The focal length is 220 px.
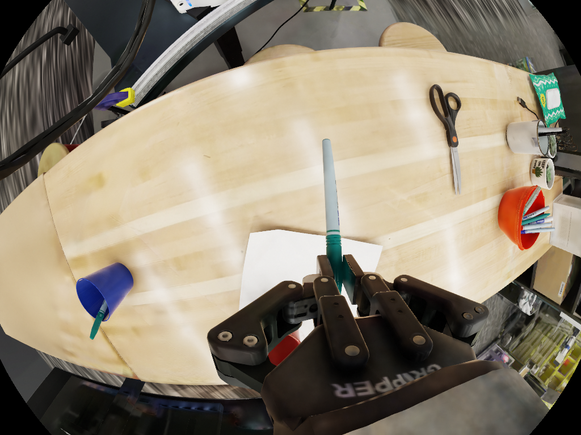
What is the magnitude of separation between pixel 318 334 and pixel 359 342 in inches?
0.76

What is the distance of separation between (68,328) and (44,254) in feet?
0.790

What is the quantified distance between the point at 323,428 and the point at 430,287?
0.323ft

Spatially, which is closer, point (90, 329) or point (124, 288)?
point (124, 288)

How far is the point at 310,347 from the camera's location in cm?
7.2

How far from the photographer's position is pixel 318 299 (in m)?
0.100

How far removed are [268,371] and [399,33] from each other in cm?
92.9

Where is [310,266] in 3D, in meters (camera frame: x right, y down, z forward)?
(0.031, 0.075, 0.335)

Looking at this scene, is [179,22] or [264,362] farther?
[179,22]

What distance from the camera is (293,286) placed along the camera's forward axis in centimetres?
11.1

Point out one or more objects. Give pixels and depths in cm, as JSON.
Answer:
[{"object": "white succulent pot", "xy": [538, 177], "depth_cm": 30.4}, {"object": "marker", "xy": [328, 186], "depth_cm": 17.6}, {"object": "black scissors", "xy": [453, 141], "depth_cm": 29.5}, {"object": "orange bowl", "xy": [508, 210], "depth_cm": 30.2}, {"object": "blue cup", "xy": [104, 281], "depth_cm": 25.6}]

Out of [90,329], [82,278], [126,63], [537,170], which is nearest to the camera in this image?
[126,63]

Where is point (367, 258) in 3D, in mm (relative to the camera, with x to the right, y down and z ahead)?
(121, 64, 331)

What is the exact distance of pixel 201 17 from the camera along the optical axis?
274mm

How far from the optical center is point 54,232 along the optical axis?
0.999 feet

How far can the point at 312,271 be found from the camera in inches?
13.32

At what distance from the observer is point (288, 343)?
1.097 feet

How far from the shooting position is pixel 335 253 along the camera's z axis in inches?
6.25
